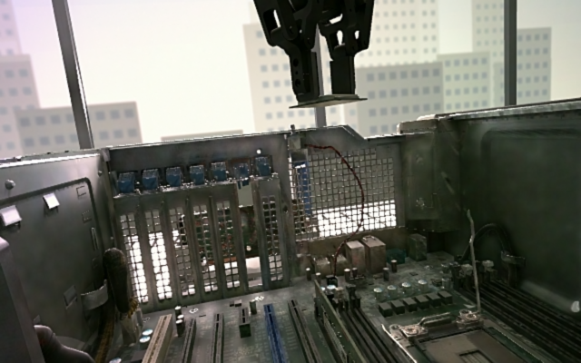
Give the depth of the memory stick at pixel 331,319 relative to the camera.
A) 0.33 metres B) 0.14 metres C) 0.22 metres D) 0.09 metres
C
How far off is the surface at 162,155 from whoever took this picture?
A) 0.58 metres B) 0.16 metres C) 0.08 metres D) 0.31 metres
D
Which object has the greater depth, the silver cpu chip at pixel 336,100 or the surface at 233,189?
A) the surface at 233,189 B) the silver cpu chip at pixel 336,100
A
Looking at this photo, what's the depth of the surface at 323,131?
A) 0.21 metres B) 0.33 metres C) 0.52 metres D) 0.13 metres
B
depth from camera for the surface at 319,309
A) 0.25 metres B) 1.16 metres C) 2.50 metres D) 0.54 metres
A
